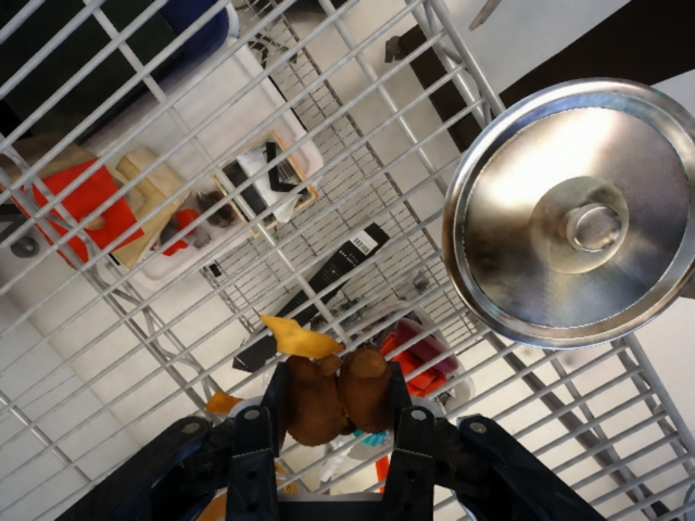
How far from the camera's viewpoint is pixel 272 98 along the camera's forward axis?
0.561 metres

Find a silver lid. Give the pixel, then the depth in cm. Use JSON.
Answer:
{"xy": [523, 230], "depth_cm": 11.5}

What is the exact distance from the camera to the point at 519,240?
0.116m

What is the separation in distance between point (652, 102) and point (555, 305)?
2.97 inches

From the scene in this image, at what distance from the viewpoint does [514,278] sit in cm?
12.0

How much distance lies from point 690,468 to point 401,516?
308 mm

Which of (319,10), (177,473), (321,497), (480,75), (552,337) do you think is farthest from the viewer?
(319,10)

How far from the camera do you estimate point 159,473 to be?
0.088 m

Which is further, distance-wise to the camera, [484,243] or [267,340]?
[267,340]

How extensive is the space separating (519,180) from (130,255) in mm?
570

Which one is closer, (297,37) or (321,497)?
(321,497)

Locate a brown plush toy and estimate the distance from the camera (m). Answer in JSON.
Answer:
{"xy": [368, 389], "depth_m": 0.129}

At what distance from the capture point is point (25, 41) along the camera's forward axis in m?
0.519

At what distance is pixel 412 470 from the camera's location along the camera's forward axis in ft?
0.267

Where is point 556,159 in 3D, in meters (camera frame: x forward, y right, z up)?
(0.110, 0.074, 0.036)

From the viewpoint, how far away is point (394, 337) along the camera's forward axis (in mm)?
650

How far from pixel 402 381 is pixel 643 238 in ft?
0.348

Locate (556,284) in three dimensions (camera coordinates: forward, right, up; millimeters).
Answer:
(119, 80, -9)

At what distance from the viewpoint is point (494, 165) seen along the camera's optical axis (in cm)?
11.3
